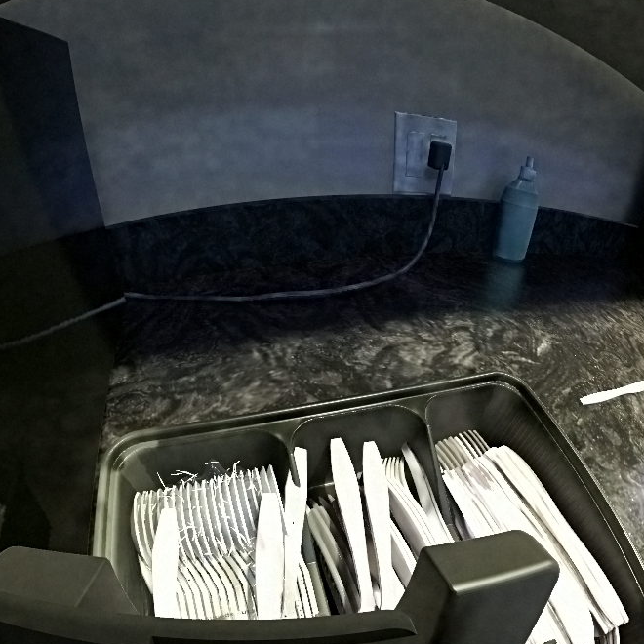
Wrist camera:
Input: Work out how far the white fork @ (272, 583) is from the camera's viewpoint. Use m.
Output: 0.146
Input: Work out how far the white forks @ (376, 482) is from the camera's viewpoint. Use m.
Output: 0.208
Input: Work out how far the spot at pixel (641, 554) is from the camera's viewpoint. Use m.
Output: 0.205
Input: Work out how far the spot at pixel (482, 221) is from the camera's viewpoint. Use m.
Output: 0.640
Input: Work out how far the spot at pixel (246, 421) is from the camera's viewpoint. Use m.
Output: 0.221
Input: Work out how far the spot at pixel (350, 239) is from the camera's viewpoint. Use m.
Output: 0.582
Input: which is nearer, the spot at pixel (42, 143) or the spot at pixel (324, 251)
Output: spot at pixel (42, 143)
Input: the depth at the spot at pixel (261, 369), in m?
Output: 0.366
